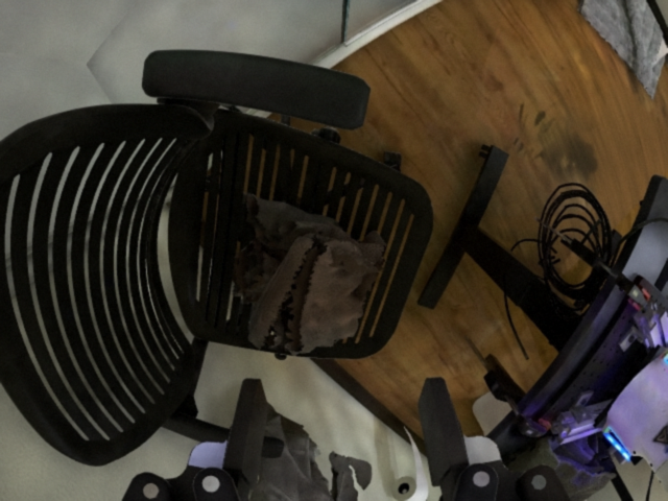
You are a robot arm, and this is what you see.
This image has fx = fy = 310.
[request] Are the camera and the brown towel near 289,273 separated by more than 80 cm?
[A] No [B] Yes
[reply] [A]
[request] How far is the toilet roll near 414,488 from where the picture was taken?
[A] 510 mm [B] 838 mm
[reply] [B]
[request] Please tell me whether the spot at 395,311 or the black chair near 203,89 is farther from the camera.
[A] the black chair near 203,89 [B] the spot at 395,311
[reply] [B]
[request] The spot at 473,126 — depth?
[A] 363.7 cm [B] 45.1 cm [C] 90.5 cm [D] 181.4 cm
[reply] [C]
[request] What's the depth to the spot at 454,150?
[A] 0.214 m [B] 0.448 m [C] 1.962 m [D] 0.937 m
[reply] [D]
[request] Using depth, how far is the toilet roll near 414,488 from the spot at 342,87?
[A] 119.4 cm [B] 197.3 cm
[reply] [A]
